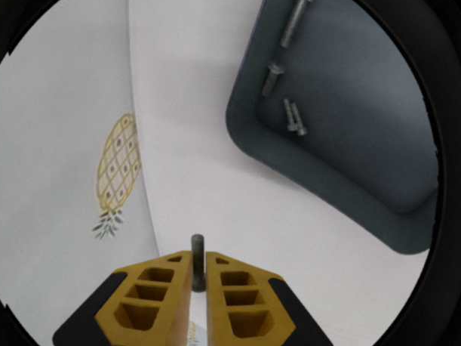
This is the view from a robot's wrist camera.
1. 3 cm forward along the gripper axis — would that still leave it short of the metal screw seen at 273,68? Answer yes or no.
yes
2. Tell me the distance between the camera and the silver long screw seen at 293,22. I need it in centimeters. A rough figure will do.
10 cm
3. Relative to my gripper, is the silver long screw seen at 293,22 on the left or the right?
right
4. Which way is the metal screw seen at 273,68, left or right of the gripper jaws?
right
5. I'm the arm. In my wrist camera, how far is the metal screw seen at 273,68 above or below where I'm pointing in centimeters? A rough figure will do.
9 cm up
6. In the wrist cam, what up/down offset separates the end effector's pointing axis from the silver long screw seen at 293,22 in centimeters? A rough figure will do.
12 cm up
